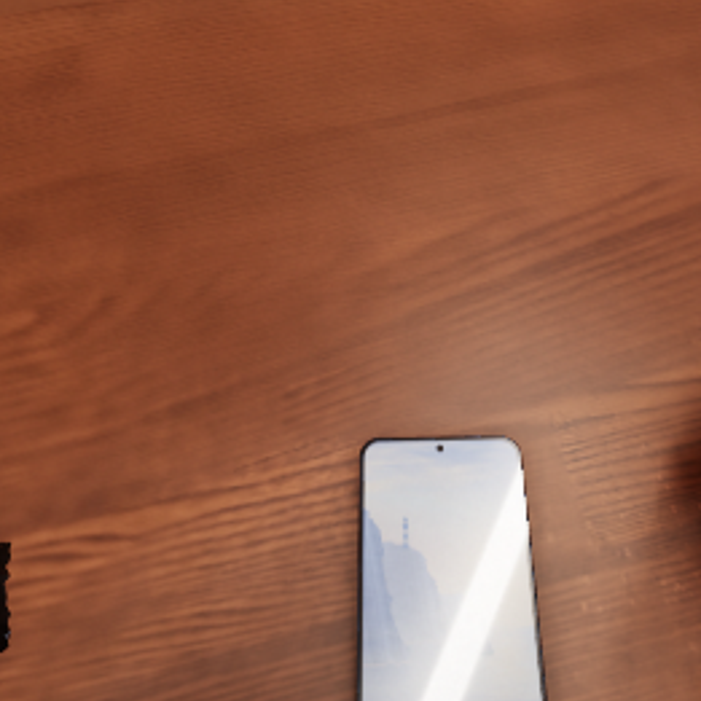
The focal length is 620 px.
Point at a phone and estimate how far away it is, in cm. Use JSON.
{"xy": [449, 576], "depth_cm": 26.7}
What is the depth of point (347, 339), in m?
0.33
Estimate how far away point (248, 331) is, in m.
0.33
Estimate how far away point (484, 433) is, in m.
0.30
